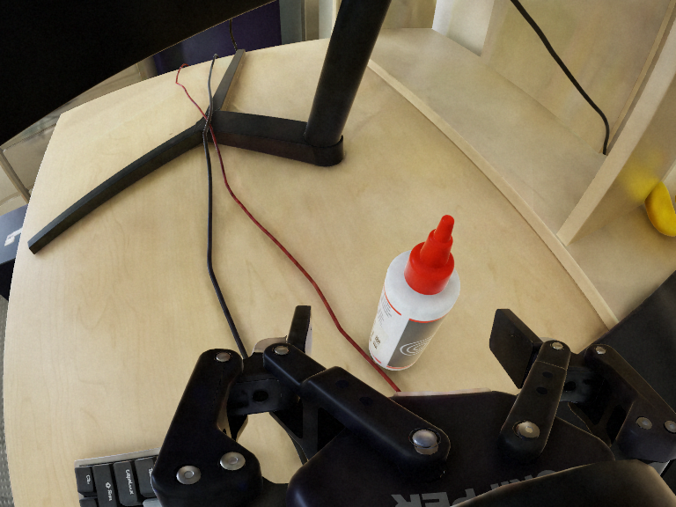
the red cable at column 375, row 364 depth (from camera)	251 millimetres
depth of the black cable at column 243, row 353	253 millimetres
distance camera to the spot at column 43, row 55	213 millimetres
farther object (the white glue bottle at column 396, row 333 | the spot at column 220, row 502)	The white glue bottle at column 396, row 333
